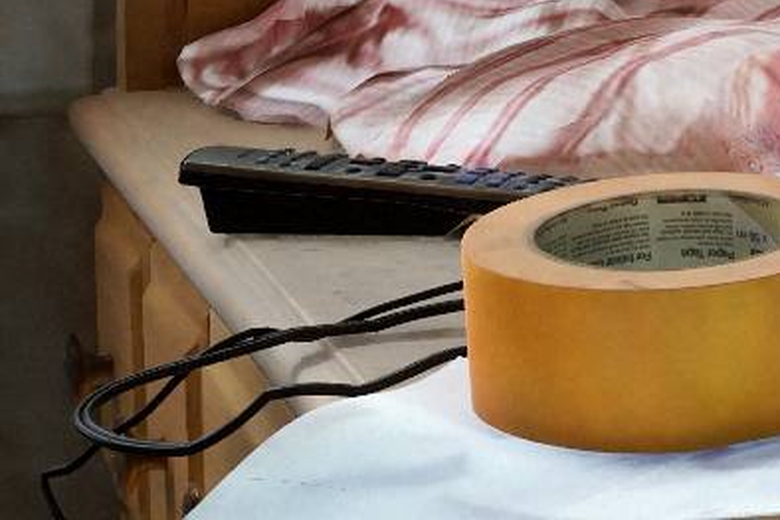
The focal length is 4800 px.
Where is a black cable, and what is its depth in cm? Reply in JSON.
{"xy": [82, 416], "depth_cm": 145.9}
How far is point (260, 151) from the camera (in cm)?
174.0
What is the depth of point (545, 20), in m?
2.002
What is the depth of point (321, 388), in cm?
141.2
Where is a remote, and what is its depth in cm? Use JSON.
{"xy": [234, 176], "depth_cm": 171.0}
